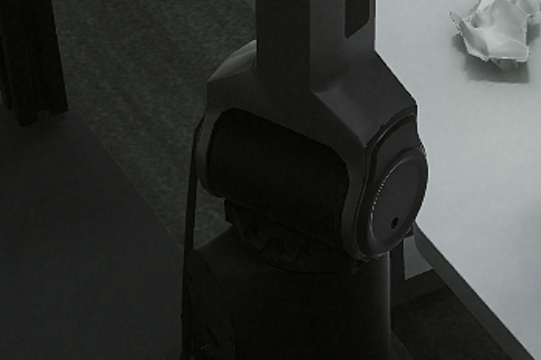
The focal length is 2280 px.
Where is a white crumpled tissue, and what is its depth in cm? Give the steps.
Position in the image: (498, 13)
Edge pixels: (449, 16), (526, 35)
Size in the image = √((526 − 449)² + (35 − 16)²) = 79 px
True size ≈ 4.9 cm
Depth = focal length × true size ÷ size in the image = 2280 × 4.9 ÷ 79 = 141.4 cm
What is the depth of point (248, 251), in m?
1.071
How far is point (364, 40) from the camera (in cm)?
102.4
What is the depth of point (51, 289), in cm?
120.4
